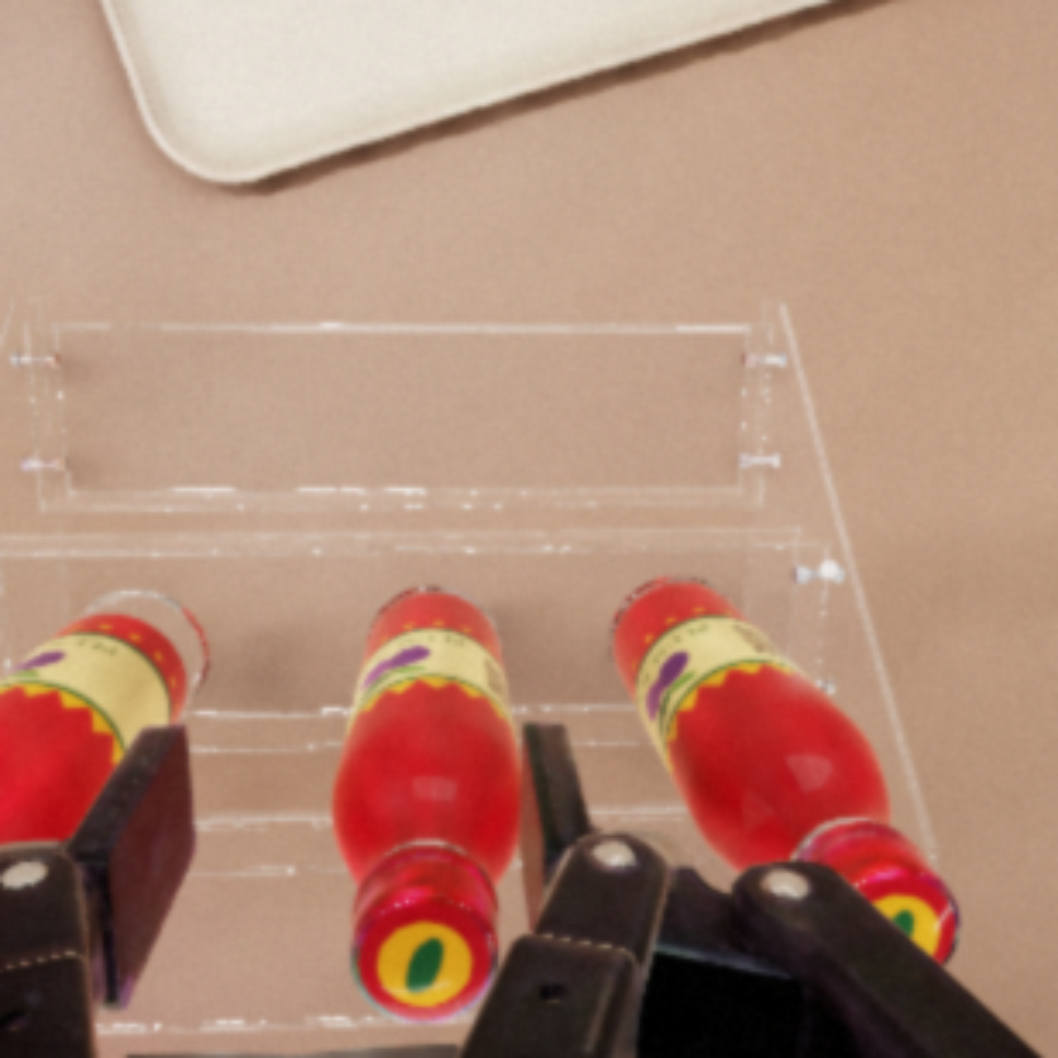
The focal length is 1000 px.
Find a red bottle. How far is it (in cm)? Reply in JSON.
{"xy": [685, 657], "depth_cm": 29.1}
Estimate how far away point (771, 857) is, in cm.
22.1
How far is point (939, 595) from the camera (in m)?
0.458
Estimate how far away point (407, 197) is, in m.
0.408
